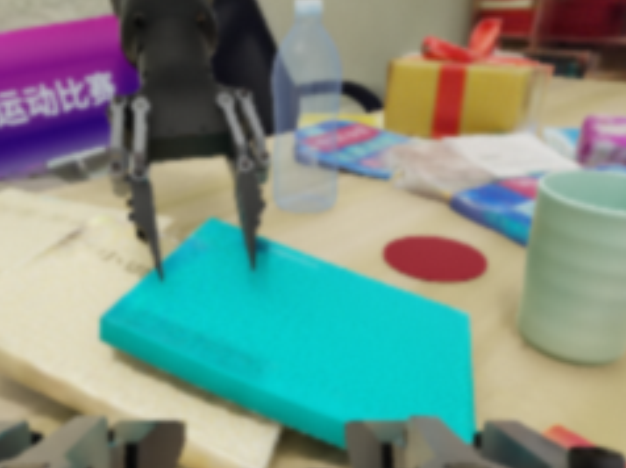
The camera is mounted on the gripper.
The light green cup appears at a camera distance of 30.0 cm.
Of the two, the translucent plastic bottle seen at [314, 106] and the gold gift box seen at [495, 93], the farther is the gold gift box.
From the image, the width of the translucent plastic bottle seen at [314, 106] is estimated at 6.7 cm.
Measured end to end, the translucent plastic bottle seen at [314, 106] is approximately 19.8 cm.
